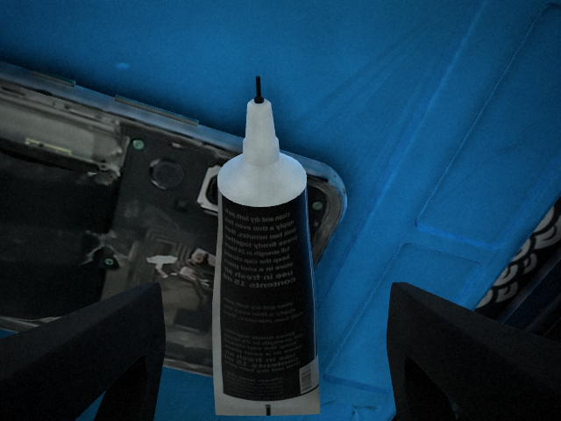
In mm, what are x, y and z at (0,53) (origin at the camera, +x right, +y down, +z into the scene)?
(-61, -34, 119)

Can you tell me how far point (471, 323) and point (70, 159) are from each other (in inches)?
3.71

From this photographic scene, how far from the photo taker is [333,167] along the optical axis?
0.14m

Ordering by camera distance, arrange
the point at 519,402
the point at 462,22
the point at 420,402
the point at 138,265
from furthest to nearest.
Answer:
the point at 138,265, the point at 462,22, the point at 420,402, the point at 519,402

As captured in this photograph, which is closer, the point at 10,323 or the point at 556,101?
the point at 556,101

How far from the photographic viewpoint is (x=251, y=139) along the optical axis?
0.11 m

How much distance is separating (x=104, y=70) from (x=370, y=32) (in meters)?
0.06

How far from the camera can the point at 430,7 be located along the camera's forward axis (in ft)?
0.37

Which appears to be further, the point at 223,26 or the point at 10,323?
the point at 10,323

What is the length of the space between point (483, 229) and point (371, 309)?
40 mm

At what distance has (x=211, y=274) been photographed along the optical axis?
14.3 cm

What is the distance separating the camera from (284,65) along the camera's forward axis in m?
0.12

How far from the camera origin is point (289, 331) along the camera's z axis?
5.24 inches

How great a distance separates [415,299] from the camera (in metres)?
0.08

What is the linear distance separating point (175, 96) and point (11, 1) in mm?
38

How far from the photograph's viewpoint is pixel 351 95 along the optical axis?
124 millimetres

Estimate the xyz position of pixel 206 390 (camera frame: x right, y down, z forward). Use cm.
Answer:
(-2.5, 6.0, 18.3)

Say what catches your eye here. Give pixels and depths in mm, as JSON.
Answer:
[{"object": "black glue tube", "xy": [278, 328], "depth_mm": 131}]
